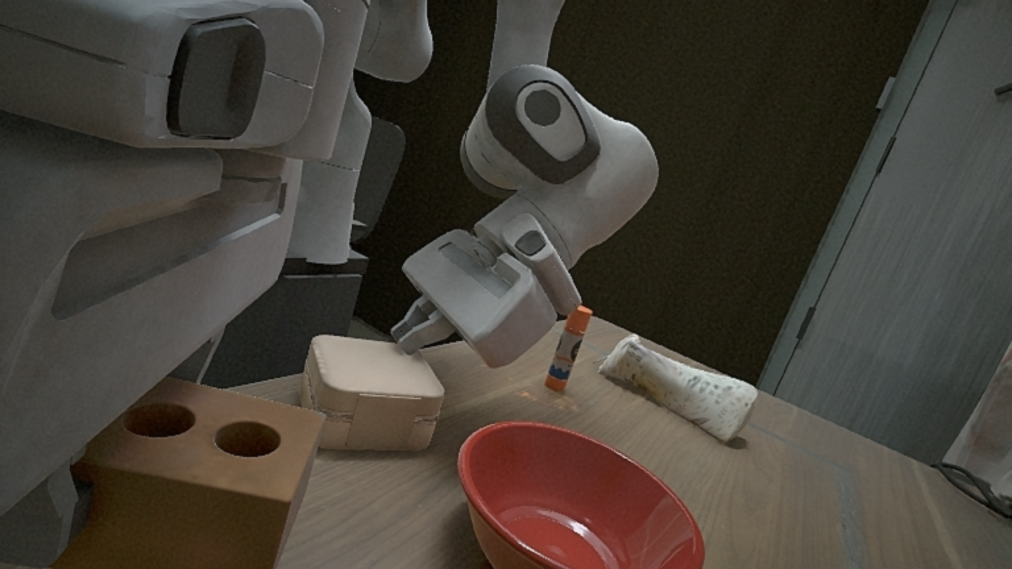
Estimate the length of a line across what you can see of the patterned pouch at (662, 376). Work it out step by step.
Real size ≈ 18.7 cm
Endpoints: (612, 351), (749, 420)
Size in pixels = √((749 − 612)² + (420 − 351)²) = 153 px
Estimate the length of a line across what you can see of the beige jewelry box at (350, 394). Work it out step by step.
Real size ≈ 12.0 cm
Endpoints: (299, 388), (441, 405)
Size in pixels = √((441 − 299)² + (405 − 388)²) = 143 px
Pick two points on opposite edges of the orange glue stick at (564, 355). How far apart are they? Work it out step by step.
Real size ≈ 7.7 cm
Endpoints: (553, 389), (574, 330)
Size in pixels = √((574 − 553)² + (389 − 330)²) = 63 px
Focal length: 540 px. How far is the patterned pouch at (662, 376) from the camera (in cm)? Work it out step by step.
Distance from the camera = focal length × real size / size in pixels = 540 × 18.7 / 153 = 66.0 cm
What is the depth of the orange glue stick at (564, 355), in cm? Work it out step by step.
Distance from the camera = focal length × real size / size in pixels = 540 × 7.7 / 63 = 66.0 cm
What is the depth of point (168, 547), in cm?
16.1
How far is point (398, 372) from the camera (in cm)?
43.6
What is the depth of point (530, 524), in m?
0.383
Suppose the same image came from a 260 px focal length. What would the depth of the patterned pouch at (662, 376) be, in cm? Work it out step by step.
Distance from the camera = focal length × real size / size in pixels = 260 × 18.7 / 153 = 31.8 cm
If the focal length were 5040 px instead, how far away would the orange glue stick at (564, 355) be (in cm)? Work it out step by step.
Distance from the camera = focal length × real size / size in pixels = 5040 × 7.7 / 63 = 616.0 cm
